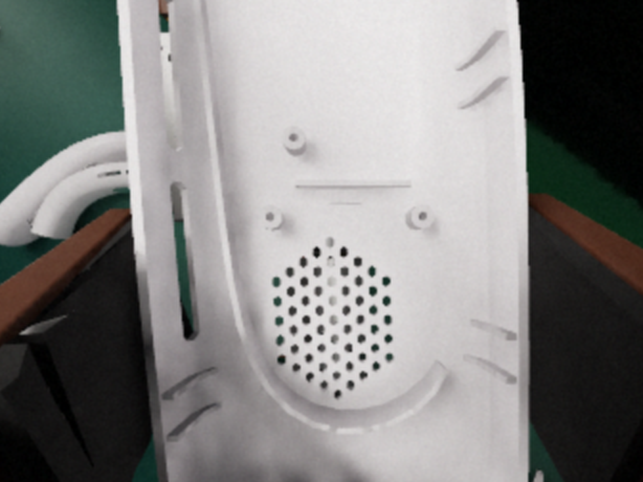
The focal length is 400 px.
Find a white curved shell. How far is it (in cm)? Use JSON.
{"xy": [416, 131], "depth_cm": 7.0}
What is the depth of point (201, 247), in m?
0.065
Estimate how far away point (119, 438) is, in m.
0.049
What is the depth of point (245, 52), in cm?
7.0
